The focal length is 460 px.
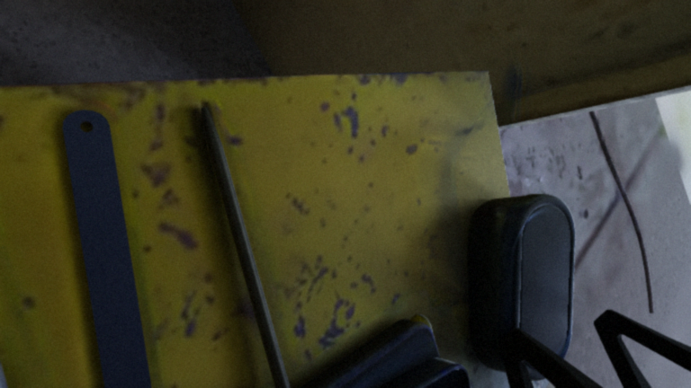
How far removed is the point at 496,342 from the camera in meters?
0.252

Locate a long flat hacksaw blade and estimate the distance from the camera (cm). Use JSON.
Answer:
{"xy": [112, 254], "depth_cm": 16.2}

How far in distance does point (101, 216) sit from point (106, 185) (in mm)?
11

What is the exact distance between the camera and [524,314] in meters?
0.249

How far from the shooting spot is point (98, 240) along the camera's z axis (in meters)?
0.160

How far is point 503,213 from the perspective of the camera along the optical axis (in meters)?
0.258

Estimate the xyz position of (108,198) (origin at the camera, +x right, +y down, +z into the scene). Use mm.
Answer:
(-83, 1, 162)

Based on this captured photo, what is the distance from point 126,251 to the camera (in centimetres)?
16.4

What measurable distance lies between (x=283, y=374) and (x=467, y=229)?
0.457ft

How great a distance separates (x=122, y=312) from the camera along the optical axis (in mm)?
162

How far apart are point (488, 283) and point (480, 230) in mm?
30

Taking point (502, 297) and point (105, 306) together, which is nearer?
point (105, 306)

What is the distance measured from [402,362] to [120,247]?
0.437 ft

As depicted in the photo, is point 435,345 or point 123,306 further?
point 435,345

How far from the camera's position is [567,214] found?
272mm

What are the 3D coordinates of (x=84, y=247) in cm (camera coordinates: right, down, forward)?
(-8.9, 1.8, 15.7)

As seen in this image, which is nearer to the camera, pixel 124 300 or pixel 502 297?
pixel 124 300

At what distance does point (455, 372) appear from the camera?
213mm
